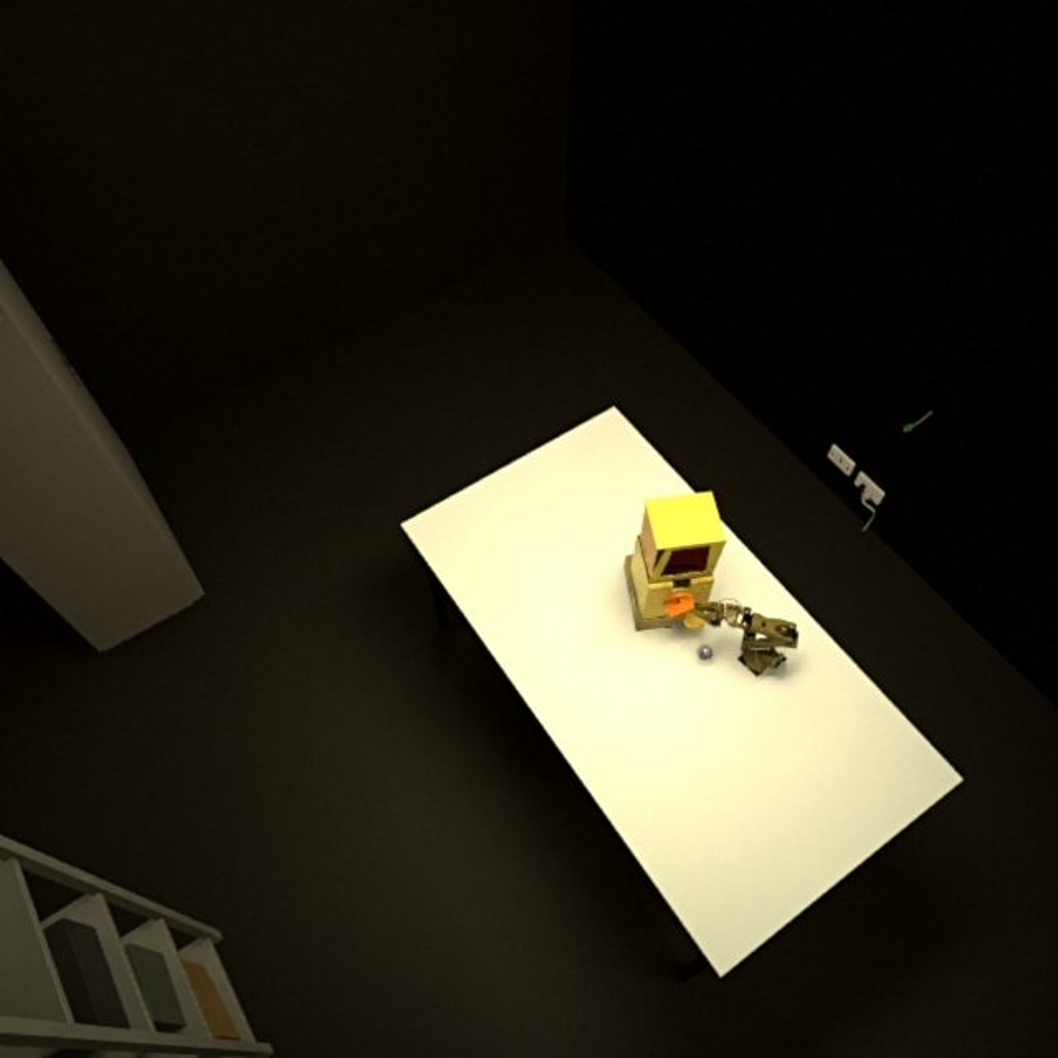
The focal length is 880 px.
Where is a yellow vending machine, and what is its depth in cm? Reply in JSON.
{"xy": [663, 586], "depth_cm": 252.3}
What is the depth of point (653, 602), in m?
2.60
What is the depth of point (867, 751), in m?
2.54
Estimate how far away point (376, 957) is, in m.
2.96
